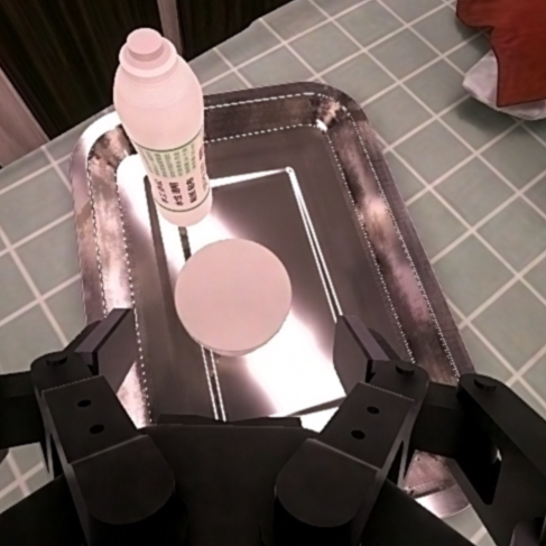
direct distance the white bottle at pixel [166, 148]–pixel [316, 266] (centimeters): 11
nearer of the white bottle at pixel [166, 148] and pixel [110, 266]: white bottle at pixel [166, 148]
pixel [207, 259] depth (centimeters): 18
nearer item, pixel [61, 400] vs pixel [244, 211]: pixel [61, 400]
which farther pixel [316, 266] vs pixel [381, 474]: pixel [316, 266]
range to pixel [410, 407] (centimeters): 8
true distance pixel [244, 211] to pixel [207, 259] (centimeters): 7
